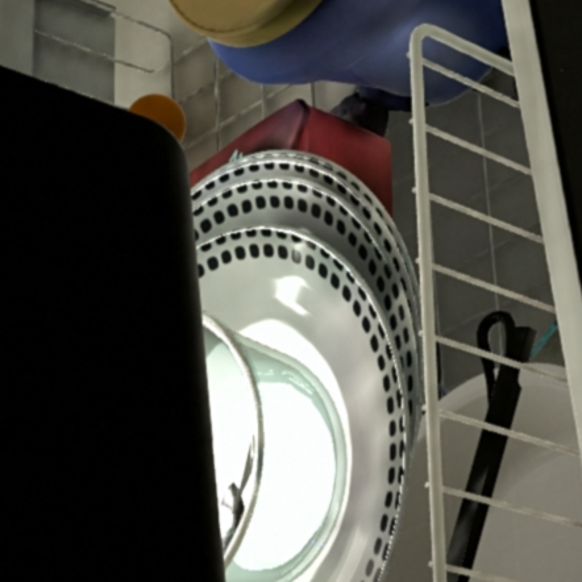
Input: How far does the spot at (469, 57) lie from the point of view of this shot?
Output: 121 cm
Input: How far does the spot at (178, 136) lie from the point of view of this shot?
Output: 143 cm
Input: How far does the spot at (474, 498) lie from the point of view of this shot?
Output: 95 cm
Input: How far does the spot at (221, 192) lie from the point of view of this shot?
Output: 124 cm
Input: How far does the spot at (179, 25) lie from the point of view of this shot?
Output: 149 cm
Input: How far does the spot at (94, 123) lie from the point of view of this shot?
Output: 78 cm
Input: I'd like to know the distance between the spot at (178, 136) and the spot at (474, 498).
Output: 54 cm
Input: Estimate the distance from the camera to the spot at (253, 165).
Output: 123 cm
